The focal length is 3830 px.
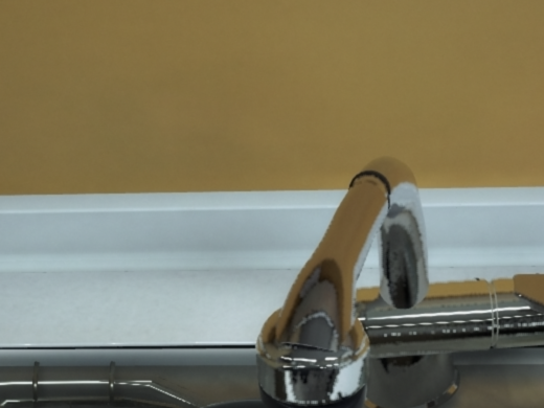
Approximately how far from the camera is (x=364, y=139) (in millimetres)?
2374

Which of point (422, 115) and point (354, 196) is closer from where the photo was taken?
point (354, 196)

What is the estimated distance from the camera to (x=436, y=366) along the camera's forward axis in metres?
2.30

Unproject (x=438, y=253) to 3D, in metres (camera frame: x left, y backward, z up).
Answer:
(-0.105, -2.403, -0.031)

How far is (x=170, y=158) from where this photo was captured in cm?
238.6

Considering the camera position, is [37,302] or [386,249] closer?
[386,249]

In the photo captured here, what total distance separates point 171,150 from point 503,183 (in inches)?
8.24

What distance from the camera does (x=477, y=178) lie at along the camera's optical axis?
7.849 feet

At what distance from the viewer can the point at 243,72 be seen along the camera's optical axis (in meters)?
2.34

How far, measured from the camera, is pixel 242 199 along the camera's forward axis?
2381 millimetres

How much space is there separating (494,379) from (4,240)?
320 mm

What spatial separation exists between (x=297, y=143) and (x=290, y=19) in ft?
0.31

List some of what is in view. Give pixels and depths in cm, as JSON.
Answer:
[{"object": "faucet", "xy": [393, 385], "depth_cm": 230.4}]

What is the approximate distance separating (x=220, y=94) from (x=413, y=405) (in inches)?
8.91

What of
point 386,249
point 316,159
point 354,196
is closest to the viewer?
point 354,196

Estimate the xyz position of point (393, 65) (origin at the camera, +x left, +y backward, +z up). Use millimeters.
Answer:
(-74, -2338, 85)

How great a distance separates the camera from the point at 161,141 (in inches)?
93.62

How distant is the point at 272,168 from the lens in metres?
2.39
